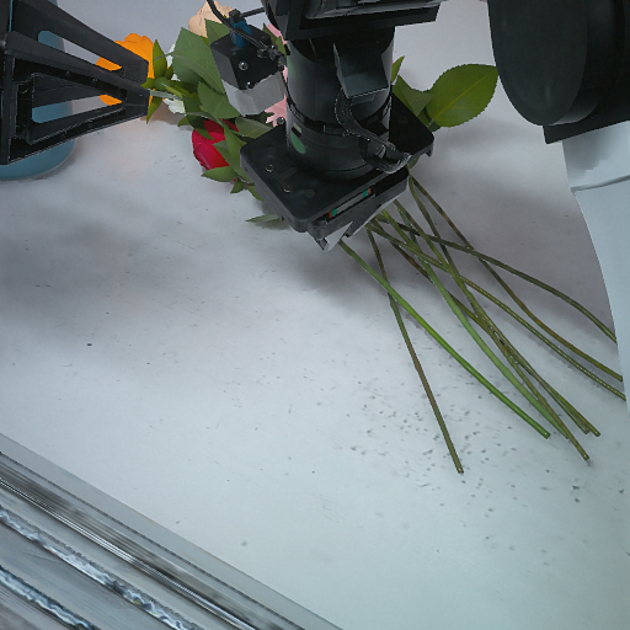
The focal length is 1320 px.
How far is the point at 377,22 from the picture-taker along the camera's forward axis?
671 mm

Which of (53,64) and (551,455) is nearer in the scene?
(53,64)

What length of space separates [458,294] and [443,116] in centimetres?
17.6

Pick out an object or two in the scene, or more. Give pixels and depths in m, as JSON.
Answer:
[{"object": "white rose", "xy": [183, 87], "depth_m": 1.003}]

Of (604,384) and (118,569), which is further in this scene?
(604,384)

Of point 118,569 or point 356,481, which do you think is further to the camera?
point 356,481

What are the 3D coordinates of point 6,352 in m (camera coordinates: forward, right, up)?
(0.810, -0.189, -0.023)

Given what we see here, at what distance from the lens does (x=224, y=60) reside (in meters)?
0.819

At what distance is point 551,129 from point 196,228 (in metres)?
0.508

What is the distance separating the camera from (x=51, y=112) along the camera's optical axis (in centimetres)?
94.5

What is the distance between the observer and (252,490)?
28.50 inches

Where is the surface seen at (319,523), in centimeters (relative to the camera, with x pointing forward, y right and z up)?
(70.6, 0.2, -11.2)

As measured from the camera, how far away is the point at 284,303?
2.820 feet

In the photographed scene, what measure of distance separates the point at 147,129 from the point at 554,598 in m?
0.527

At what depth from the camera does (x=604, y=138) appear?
16.23 inches

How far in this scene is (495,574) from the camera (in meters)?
0.682

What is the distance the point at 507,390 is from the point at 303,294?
15.4 centimetres

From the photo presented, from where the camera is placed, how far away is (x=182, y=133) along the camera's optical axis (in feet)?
3.376
